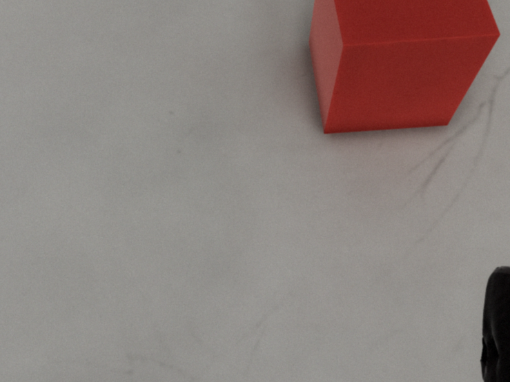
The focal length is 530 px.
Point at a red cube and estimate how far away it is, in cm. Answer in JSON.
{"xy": [420, 23], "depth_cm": 17.1}
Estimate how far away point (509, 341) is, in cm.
8.4
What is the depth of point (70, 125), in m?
0.220
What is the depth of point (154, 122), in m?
0.219
